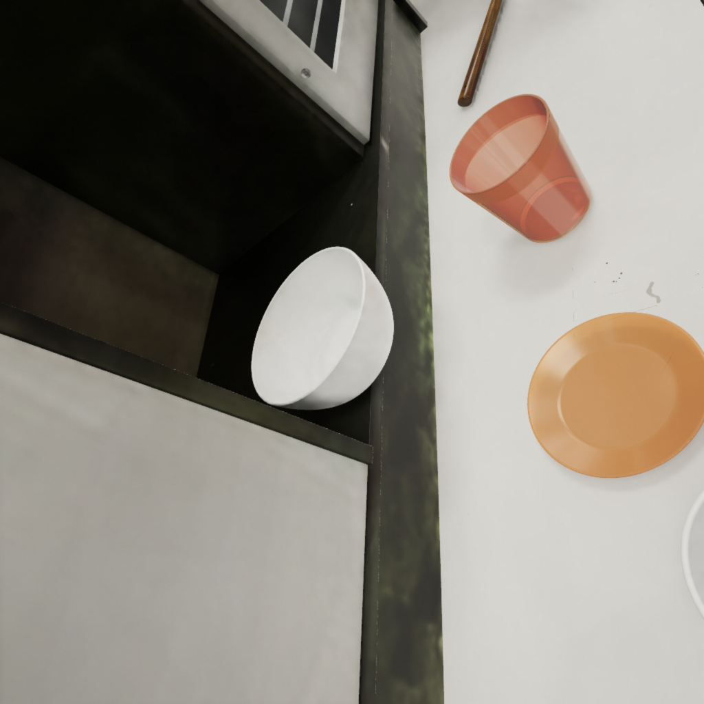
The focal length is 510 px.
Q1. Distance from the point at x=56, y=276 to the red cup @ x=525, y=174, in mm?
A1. 431

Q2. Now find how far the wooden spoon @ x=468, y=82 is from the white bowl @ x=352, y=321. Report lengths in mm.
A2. 312

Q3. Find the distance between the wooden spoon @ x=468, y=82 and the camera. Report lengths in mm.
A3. 525

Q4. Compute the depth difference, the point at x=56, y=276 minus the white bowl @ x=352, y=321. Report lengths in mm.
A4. 110

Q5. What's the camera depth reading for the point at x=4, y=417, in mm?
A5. 188

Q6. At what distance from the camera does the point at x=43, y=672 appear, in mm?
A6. 172

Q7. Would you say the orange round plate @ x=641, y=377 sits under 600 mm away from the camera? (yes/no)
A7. yes

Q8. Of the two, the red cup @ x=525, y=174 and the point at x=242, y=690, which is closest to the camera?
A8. point at x=242, y=690

